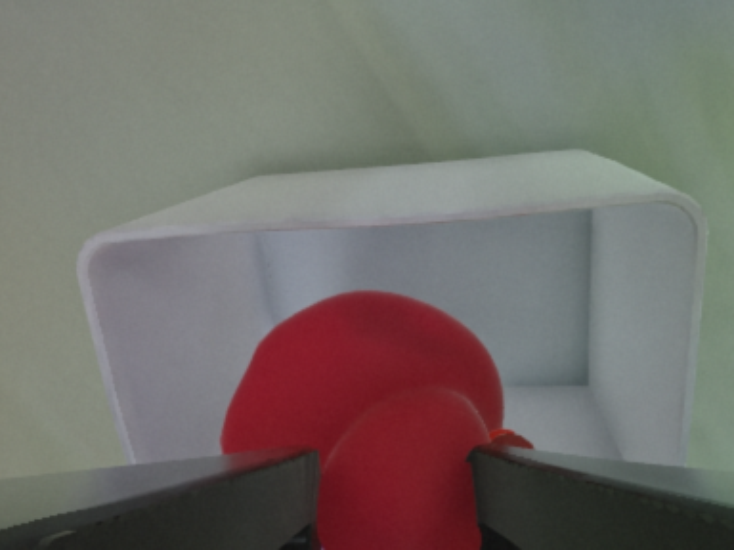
From where this photo was taken, how far away is the spot at (190, 211)? Tell me briefly.
Answer:
Somewhere near 10.9 centimetres.
From where this photo was taken, how far away is the spot at (388, 489)? Tell me briefly.
Answer:
Somewhere near 6.5 centimetres.
From where this photo was taken, how far away is the spot at (528, 172)? Tell me briefly.
Answer:
Somewhere near 11.1 centimetres.
From where this photo was taken, how far away is the spot at (218, 356)? Tell me briefly.
Answer:
Somewhere near 14.5 centimetres.
